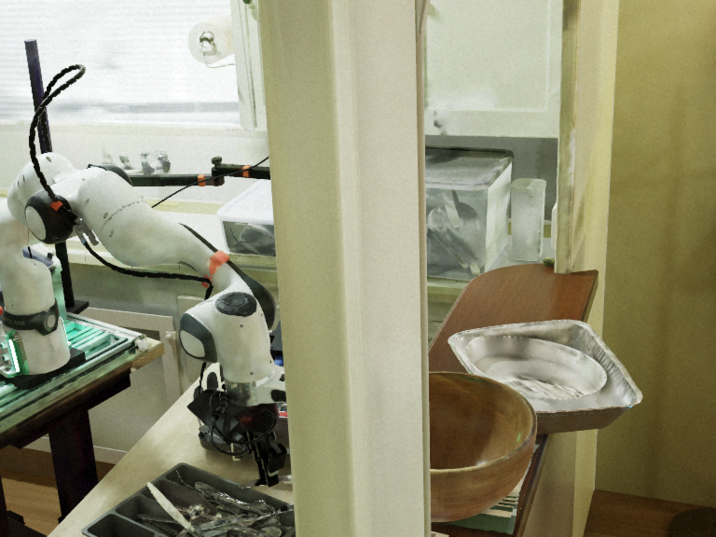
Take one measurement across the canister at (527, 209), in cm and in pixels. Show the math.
Physical size ≈ 22.0 cm
Edge pixels: (524, 259), (529, 178)
Size in the image = √((529 − 524)² + (259 − 178)²) = 81 px
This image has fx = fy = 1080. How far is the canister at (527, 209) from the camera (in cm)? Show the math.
Depth = focal length × physical size ÷ size in the image = 1080 × 22.0 ÷ 81 = 293.3 cm
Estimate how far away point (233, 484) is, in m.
1.914
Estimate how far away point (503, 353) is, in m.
1.985
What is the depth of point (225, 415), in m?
1.774
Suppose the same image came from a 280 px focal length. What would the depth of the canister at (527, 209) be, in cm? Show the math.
Depth = focal length × physical size ÷ size in the image = 280 × 22.0 ÷ 81 = 76.0 cm
